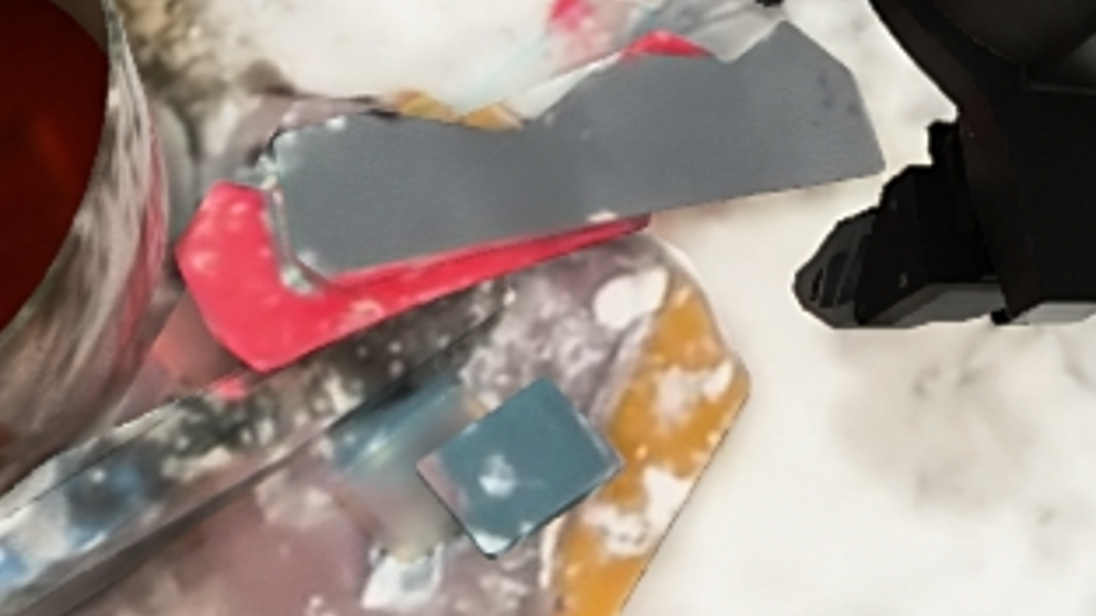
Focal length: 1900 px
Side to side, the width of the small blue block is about 4cm.
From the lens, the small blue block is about 46cm away.
